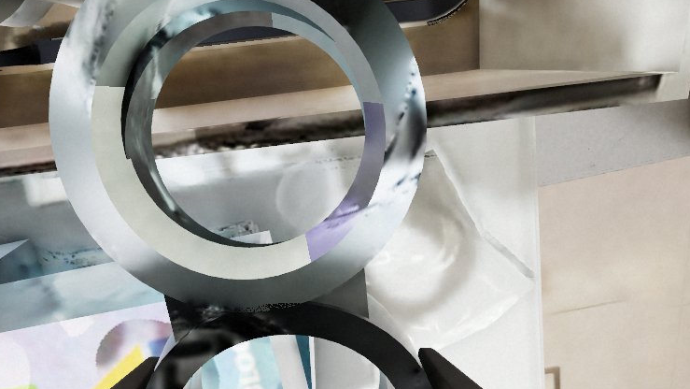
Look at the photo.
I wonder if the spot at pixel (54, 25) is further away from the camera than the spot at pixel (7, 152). yes
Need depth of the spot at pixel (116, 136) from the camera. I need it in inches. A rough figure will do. 3
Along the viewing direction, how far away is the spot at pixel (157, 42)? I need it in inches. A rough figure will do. 3
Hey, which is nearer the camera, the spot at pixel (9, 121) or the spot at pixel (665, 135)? spot at pixel (9, 121)
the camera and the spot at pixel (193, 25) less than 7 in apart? yes
